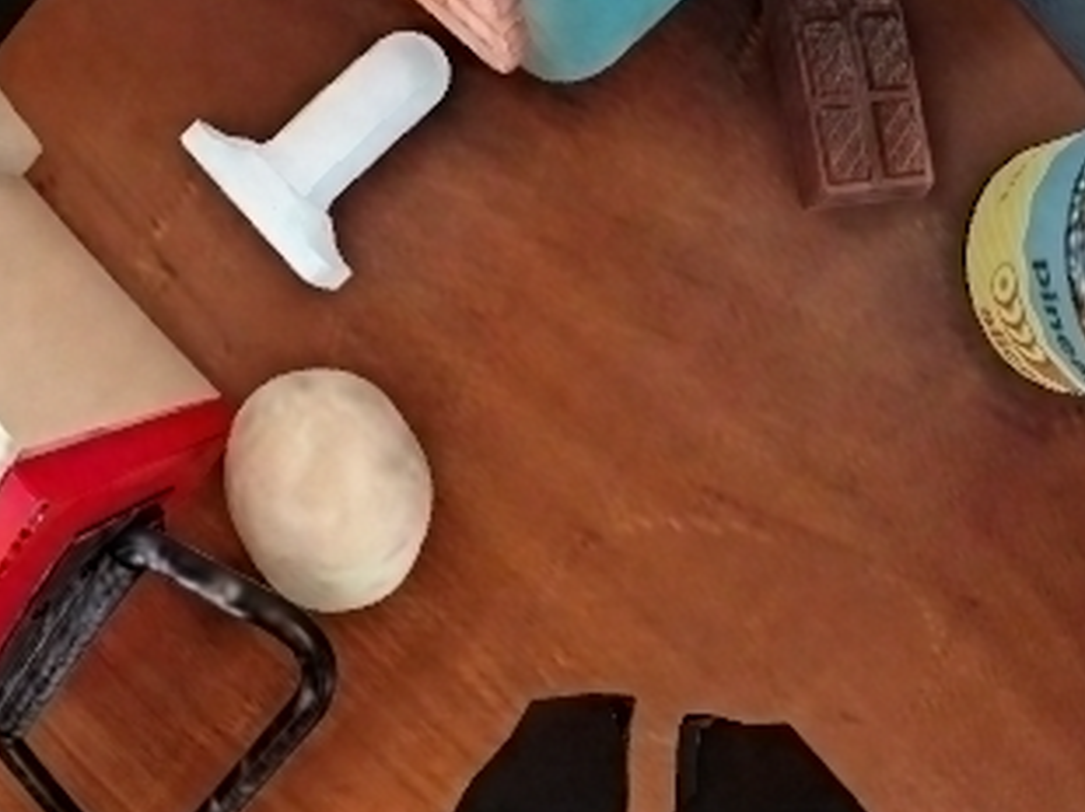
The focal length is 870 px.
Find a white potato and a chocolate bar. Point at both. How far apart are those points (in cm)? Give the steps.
White potato: pixel (320, 512), depth ~ 16.7 cm
Chocolate bar: pixel (827, 99), depth ~ 17.8 cm
Offset across the image ~ 13.9 cm
Depth offset = 17.8 - 16.7 = 1.1 cm
Total distance = sqrt(offset across the image**2 + depth offset**2) = sqrt(13.9**2 + 1.1**2) = 13.9 cm
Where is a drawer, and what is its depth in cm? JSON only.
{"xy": [1, 341], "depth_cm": 12.8}
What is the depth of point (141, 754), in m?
0.211
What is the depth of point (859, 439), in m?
0.204
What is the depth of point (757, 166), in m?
0.192
